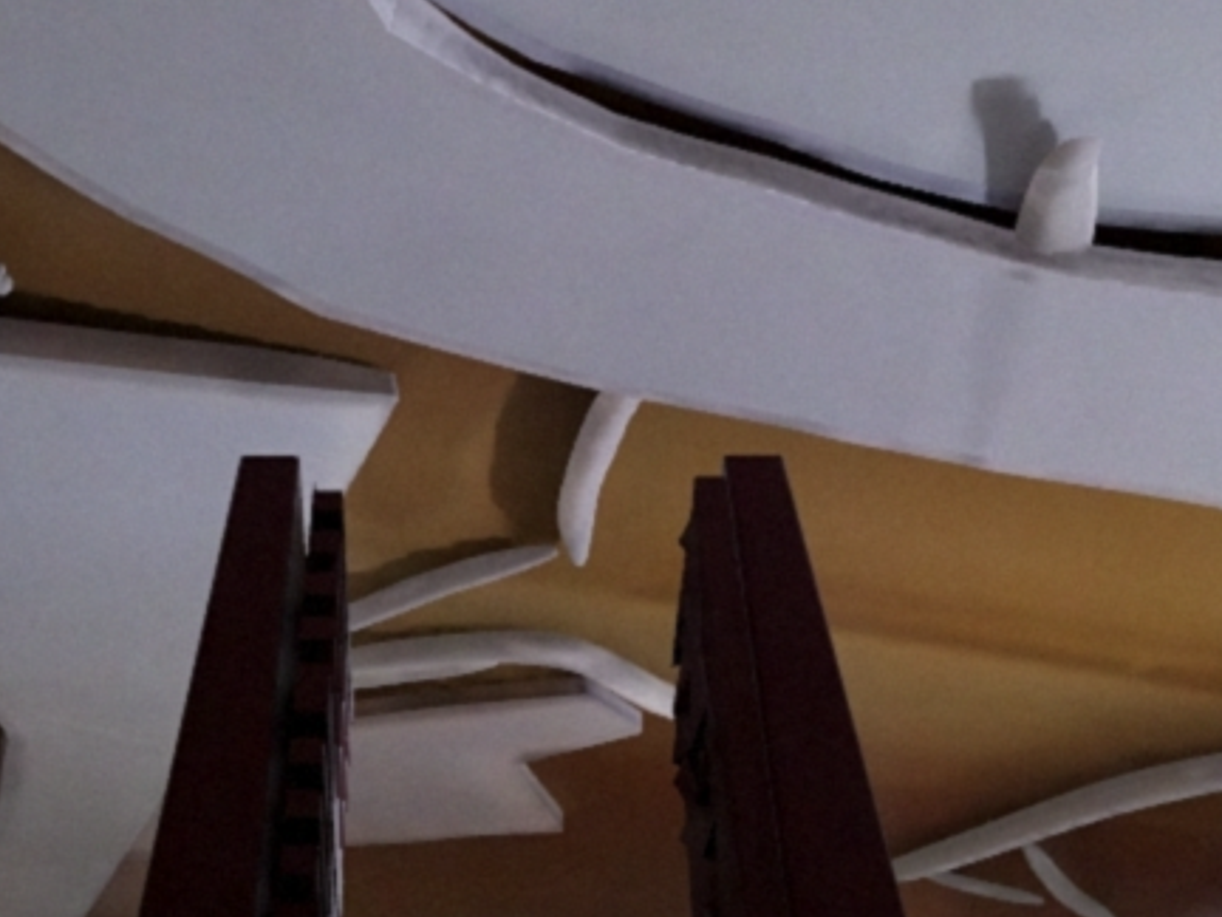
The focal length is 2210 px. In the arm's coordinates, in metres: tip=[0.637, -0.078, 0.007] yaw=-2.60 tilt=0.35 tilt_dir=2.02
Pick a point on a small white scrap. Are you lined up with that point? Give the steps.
Small white scrap: at (1062, 233)
Spot straight below the gripper: (525, 24)
Error right in the picture ≈ 0.048 m
Error up in the picture ≈ -0.023 m
Picture right, in the arm's axes = (cos(yaw), sin(yaw)) = (cos(-2.60), sin(-2.60)) = (-0.857, -0.516)
Picture up, in the arm's axes = (-sin(yaw), cos(yaw)) = (0.516, -0.857)
Move = error right × picture right + error up × picture up = 0.048 × (-0.857, -0.516) + (-0.023) × (0.516, -0.857) = (-0.053, -0.005) m
Target = tip + move = (0.637, -0.078) + (-0.053, -0.005) = (0.584, -0.083) m
Distance to move = √((-0.053)² + (-0.005)²) = 0.053 m
Lined up (within 0.02 m)? 0.053 ≥ 0.02, so no
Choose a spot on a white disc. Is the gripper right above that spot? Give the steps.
White disc: at (241, 80)
Spot straight below the gripper: (525, 24)
Error right in the picture ≈ -0.023 m
Error up in the picture ≈ -0.001 m
Picture right, in the arm's axes = (cos(yaw), sin(yaw)) = (cos(-2.60), sin(-2.60)) = (-0.857, -0.516)
Picture up, in the arm's axes = (-sin(yaw), cos(yaw)) = (0.516, -0.857)
Move = error right × picture right + error up × picture up = -0.023 × (-0.857, -0.516) + (-0.001) × (0.516, -0.857) = (0.019, 0.013) m
Target = tip + move = (0.637, -0.078) + (0.019, 0.013) = (0.656, -0.065) m
Distance to move = √(0.019² + 0.013²) = 0.023 m
Lined up (within 0.02 m)? 0.023 ≥ 0.02, so no
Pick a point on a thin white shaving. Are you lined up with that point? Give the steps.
Thin white shaving: at (561, 649)
Spot straight below the gripper: (525, 24)
Error right in the picture ≈ 0.007 m
Error up in the picture ≈ -0.122 m
Picture right, in the arm's axes = (cos(yaw), sin(yaw)) = (cos(-2.60), sin(-2.60)) = (-0.857, -0.516)
Picture up, in the arm's axes = (-sin(yaw), cos(yaw)) = (0.516, -0.857)
Move = error right × picture right + error up × picture up = 0.007 × (-0.857, -0.516) + (-0.122) × (0.516, -0.857) = (-0.069, 0.101) m
Target = tip + move = (0.637, -0.078) + (-0.069, 0.101) = (0.568, 0.023) m
Distance to move = √((-0.069)² + 0.101²) = 0.122 m
Lined up (within 0.02 m)? 0.122 ≥ 0.02, so no
